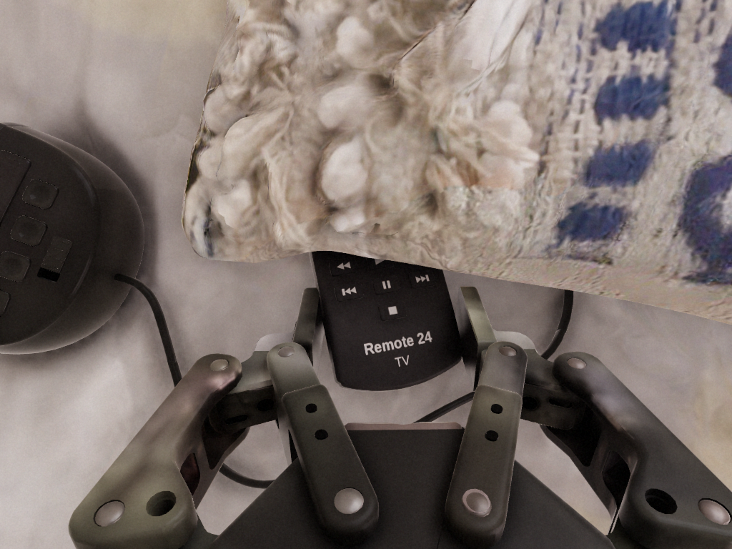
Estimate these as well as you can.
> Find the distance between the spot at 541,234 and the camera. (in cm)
Estimated at 15.8 centimetres.
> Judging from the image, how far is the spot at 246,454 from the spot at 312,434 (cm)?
That's roughly 13.5 centimetres.
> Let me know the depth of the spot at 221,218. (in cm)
Roughly 14.9 centimetres.
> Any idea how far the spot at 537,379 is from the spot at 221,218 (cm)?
Looks like 10.7 centimetres.
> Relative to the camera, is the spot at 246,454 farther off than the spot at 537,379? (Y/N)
Y
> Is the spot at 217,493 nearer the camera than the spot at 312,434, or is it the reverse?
the spot at 312,434
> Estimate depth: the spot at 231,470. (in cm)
The depth is 21.3 centimetres.
